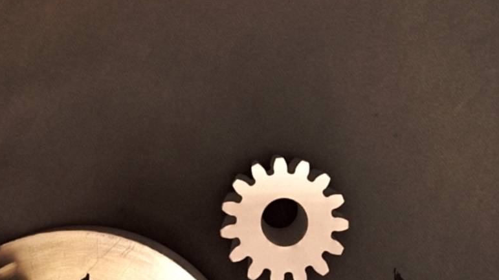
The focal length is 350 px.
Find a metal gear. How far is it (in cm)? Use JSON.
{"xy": [248, 228], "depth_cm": 11.4}
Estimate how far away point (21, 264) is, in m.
0.13
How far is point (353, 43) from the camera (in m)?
0.15
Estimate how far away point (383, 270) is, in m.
0.14
